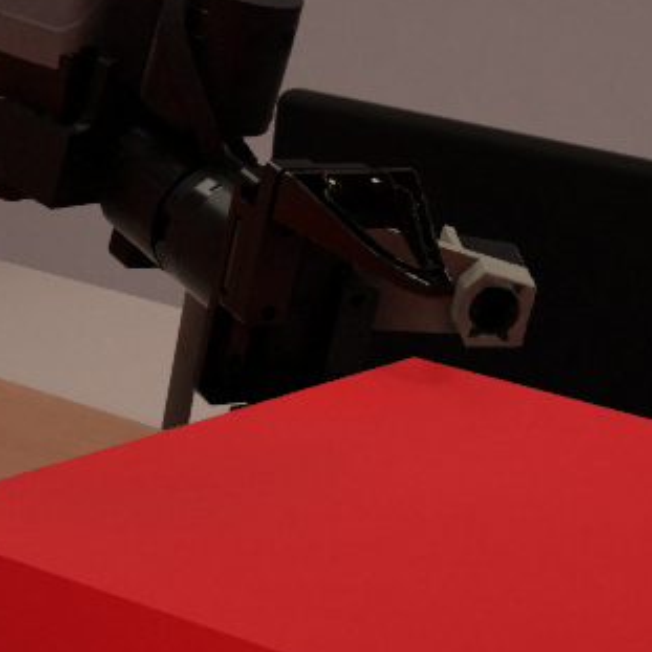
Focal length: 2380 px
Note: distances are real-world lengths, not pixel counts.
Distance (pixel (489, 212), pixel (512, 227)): 18 millimetres
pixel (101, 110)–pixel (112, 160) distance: 22 millimetres
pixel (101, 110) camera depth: 1024 millimetres
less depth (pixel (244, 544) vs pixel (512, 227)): Pixel (244, 544)
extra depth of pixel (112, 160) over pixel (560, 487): 246 millimetres
